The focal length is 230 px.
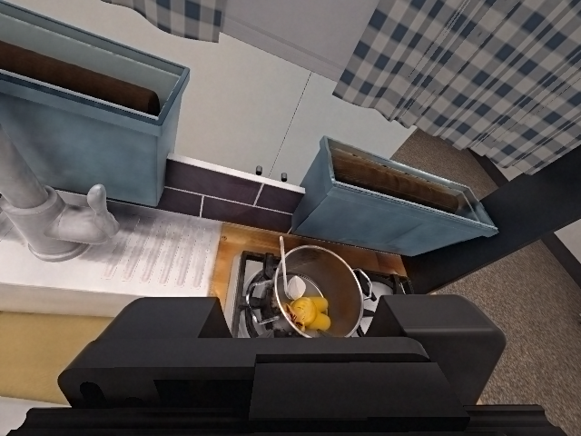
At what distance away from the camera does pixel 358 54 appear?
165 millimetres

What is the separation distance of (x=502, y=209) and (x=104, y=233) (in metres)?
0.456

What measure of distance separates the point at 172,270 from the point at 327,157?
0.719 ft

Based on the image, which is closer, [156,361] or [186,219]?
[156,361]

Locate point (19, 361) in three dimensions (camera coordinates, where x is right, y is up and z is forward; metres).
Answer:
(-0.302, -0.160, 0.254)

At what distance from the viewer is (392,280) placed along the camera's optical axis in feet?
1.146

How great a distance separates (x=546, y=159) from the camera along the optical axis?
23.9cm

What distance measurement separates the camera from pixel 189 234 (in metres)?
0.302

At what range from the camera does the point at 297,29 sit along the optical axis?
15.8 centimetres

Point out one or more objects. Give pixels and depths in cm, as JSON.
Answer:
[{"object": "blue bin", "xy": [340, 212], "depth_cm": 24.8}, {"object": "faucet lever", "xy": [83, 227], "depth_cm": 20.9}, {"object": "white spoon", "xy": [293, 285], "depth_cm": 27.0}]

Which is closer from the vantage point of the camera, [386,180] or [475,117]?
[475,117]

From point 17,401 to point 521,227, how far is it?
1.896 feet

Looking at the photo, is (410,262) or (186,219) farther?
(410,262)

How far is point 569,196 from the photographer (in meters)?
0.236

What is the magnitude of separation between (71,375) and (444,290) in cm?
148.5

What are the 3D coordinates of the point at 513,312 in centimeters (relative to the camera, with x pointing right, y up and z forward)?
(127.8, -53.9, 130.5)

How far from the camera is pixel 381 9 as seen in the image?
0.145 m

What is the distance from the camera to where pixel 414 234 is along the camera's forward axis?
29.7 centimetres
